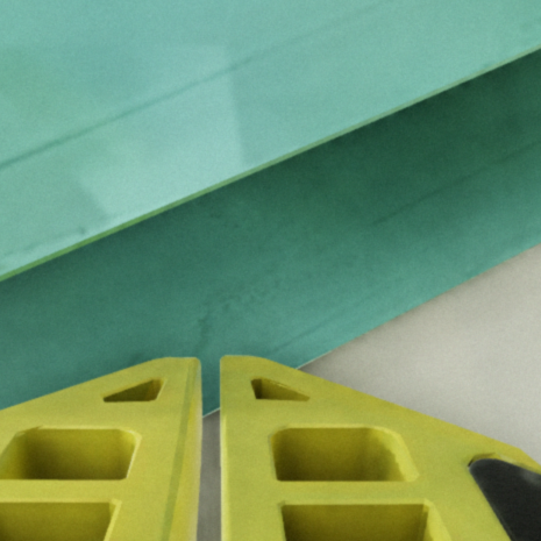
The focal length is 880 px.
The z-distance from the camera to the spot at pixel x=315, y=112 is 9 cm.
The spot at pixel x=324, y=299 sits 12 cm from the camera.
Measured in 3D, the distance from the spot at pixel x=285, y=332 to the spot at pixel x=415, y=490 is 5 cm.
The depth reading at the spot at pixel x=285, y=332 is 12 cm.
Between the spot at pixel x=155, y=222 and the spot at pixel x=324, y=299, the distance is 3 cm.
